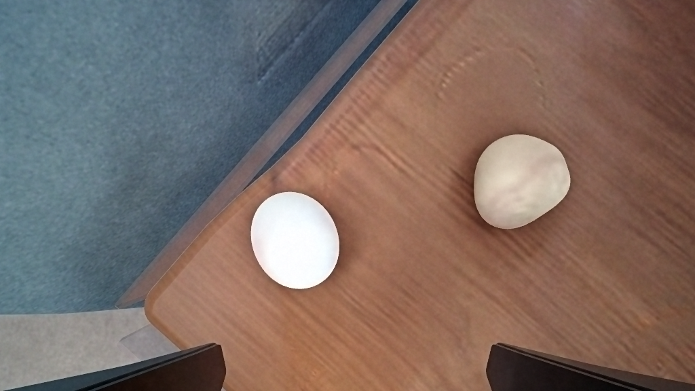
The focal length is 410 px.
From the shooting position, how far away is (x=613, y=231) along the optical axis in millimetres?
233

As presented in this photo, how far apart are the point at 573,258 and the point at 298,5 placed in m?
0.231

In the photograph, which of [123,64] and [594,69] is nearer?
[123,64]

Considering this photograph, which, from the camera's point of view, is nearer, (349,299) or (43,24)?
(43,24)

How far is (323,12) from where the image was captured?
0.297 meters

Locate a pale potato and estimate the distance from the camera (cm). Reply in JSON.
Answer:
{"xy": [541, 174], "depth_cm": 20.1}

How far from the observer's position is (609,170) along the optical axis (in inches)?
9.27

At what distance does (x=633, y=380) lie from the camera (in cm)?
6.3

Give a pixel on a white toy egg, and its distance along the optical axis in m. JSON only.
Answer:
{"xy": [303, 236], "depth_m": 0.194}

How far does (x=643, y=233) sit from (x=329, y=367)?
193 mm

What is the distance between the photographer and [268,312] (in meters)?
0.233

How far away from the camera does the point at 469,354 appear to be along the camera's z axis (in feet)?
0.756

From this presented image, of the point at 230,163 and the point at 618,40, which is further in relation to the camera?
the point at 230,163

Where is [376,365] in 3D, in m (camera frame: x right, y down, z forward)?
(0.016, 0.095, 0.230)

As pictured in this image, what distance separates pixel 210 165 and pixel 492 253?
205 millimetres

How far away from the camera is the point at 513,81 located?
0.239m

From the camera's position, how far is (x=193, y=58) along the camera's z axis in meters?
0.238

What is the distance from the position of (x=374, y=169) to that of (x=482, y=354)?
120 millimetres

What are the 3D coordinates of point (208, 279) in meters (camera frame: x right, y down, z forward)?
(-0.079, 0.048, 0.234)
